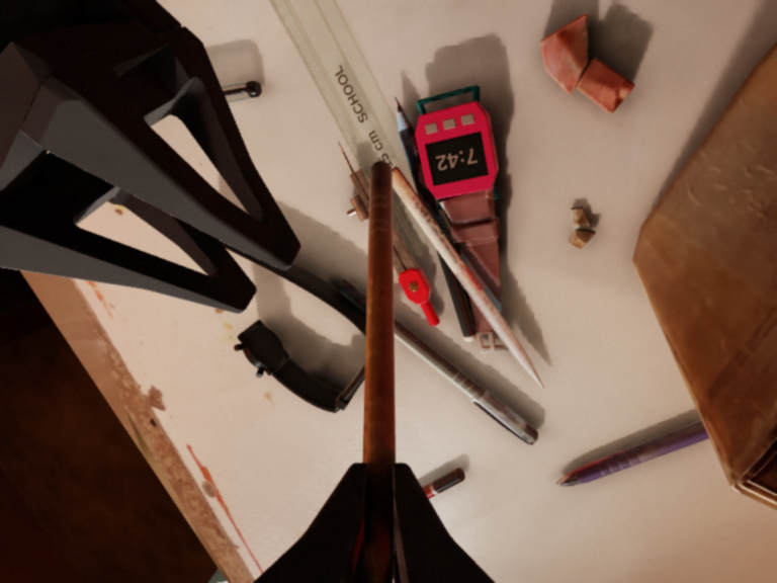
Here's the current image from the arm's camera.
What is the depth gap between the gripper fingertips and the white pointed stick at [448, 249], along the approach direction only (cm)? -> 17.1
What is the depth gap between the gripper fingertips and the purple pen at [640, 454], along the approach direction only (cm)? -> 14.4
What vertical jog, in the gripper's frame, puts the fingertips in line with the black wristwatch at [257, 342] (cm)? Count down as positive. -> 6.8
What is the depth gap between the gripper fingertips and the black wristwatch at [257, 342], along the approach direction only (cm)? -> 19.8
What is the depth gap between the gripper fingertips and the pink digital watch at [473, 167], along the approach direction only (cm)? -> 16.8
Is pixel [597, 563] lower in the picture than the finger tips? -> yes
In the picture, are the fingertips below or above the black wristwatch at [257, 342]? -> below
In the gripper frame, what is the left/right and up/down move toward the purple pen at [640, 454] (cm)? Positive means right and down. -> [14.3, 11.1]
